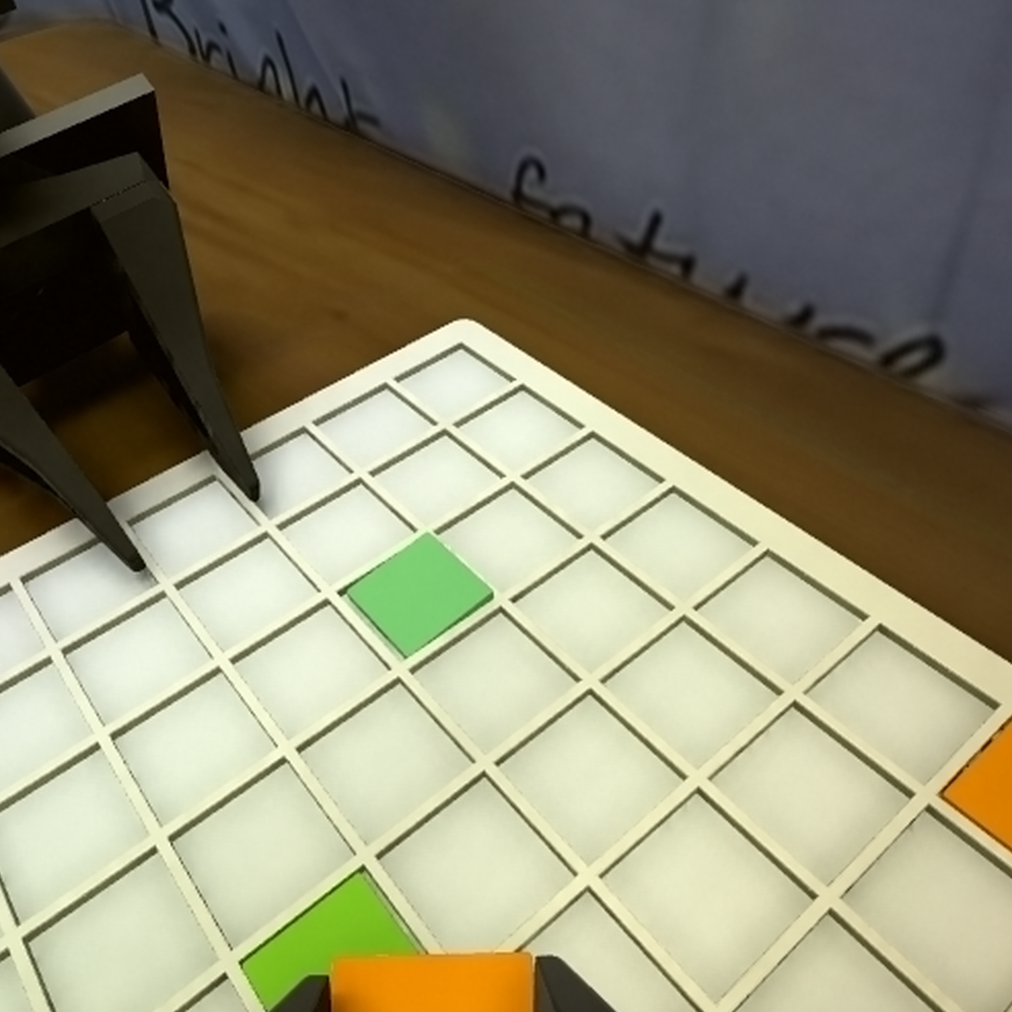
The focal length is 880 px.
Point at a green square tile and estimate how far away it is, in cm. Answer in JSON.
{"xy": [432, 595], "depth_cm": 20.8}
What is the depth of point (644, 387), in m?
0.27
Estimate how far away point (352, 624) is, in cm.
20.7
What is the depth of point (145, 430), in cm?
27.2
